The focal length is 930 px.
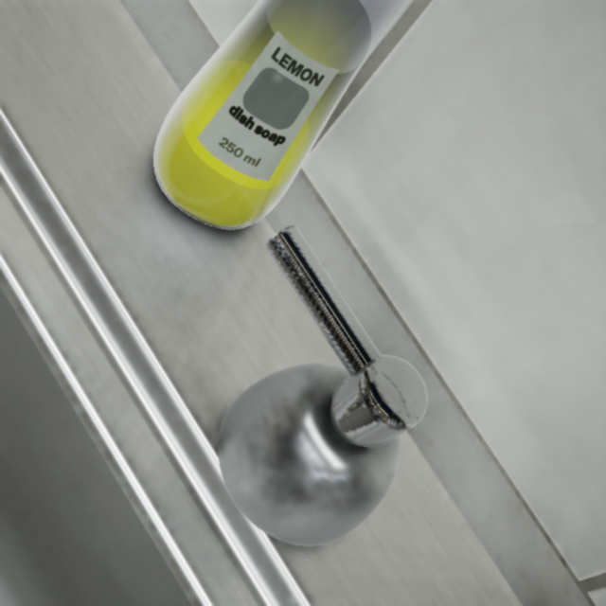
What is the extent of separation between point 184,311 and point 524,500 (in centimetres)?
15.1

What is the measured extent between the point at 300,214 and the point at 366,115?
0.052 meters

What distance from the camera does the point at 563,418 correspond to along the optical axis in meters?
0.332

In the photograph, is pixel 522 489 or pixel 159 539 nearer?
pixel 159 539

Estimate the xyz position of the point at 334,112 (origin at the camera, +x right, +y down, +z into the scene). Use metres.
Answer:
(0.012, -0.074, 0.362)

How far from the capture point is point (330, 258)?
376mm

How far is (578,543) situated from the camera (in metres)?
0.348

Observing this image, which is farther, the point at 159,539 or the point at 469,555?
the point at 469,555

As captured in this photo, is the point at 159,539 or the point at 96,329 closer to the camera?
the point at 159,539

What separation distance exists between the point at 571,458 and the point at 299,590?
11.1cm

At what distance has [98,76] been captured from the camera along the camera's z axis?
35.6 centimetres

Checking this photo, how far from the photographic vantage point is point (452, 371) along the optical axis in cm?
36.4

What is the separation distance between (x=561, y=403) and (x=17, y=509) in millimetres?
210

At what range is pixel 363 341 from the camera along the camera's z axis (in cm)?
27.3

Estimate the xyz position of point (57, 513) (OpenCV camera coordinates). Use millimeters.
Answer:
(-90, 77, 341)

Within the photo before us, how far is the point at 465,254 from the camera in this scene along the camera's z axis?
0.338 meters

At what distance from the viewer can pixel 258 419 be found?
292 mm

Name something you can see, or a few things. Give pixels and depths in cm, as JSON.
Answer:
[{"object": "yellow soap bottle", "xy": [234, 131], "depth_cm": 30.7}, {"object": "faucet handle", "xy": [375, 414], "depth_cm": 26.4}]
